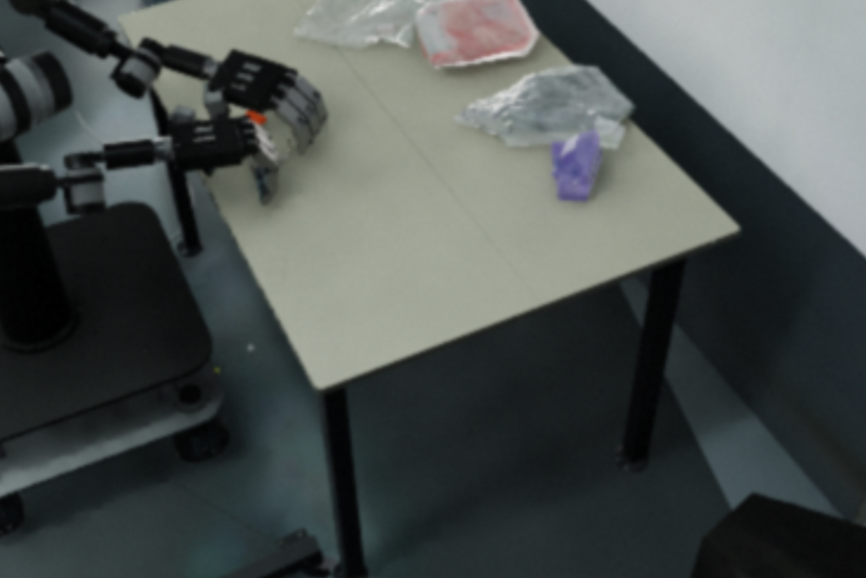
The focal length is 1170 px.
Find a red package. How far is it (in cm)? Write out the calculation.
Position in the image: (487, 29)
Opposite edges: (420, 37), (530, 19)
Size in pixels = sqrt((530 - 420)^2 + (37 - 19)^2) = 111 px
Real size ≈ 23.0 cm
Distance from the camera = focal length * real size / size in pixels = 1170 * 23.0 / 111 = 242.4 cm
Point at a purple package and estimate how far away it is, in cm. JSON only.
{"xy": [572, 159], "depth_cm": 212.0}
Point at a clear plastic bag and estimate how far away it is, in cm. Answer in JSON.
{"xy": [376, 3], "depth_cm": 253.7}
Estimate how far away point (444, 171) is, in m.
2.211
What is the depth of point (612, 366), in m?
2.787
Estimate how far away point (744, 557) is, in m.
1.875
